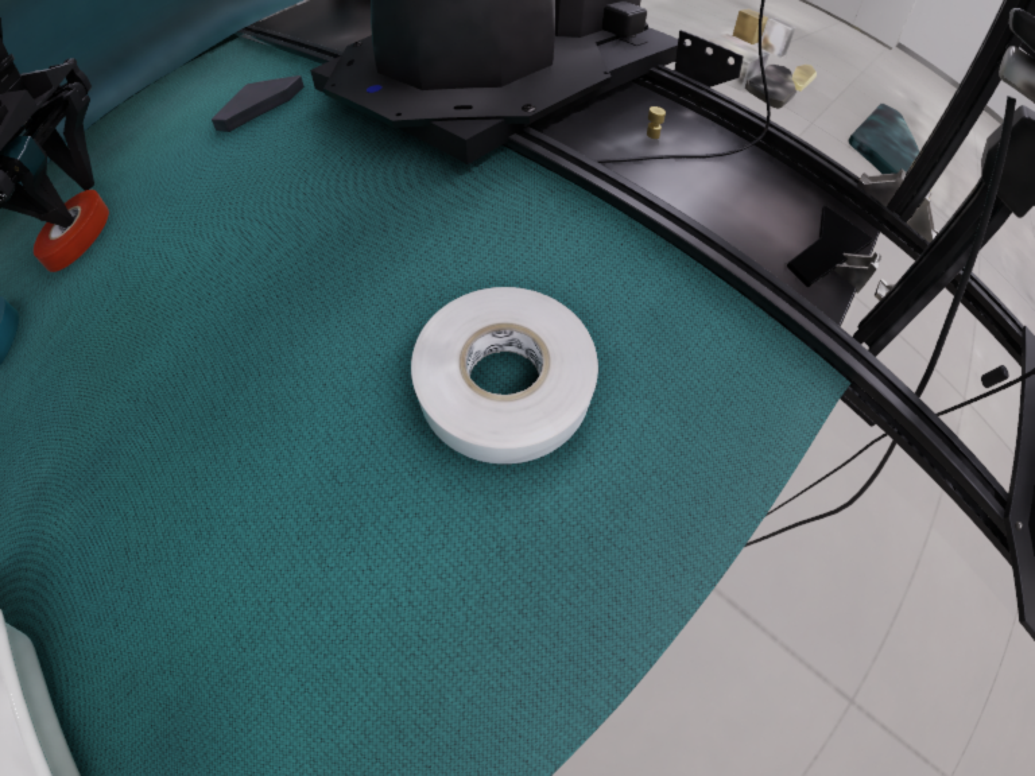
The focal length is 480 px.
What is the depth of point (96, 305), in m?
0.233
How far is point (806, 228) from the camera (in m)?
0.273
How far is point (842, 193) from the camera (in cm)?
29.0
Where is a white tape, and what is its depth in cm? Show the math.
Pixel: (457, 334)
Edge pixels: (411, 375), (597, 375)
Span in the image = 597 - 411 = 186 px
True span ≈ 7.5 cm
Depth = focal length × true span / span in the image = 480 × 7.5 / 186 = 19.4 cm
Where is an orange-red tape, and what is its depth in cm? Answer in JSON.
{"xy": [93, 216], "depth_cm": 25.4}
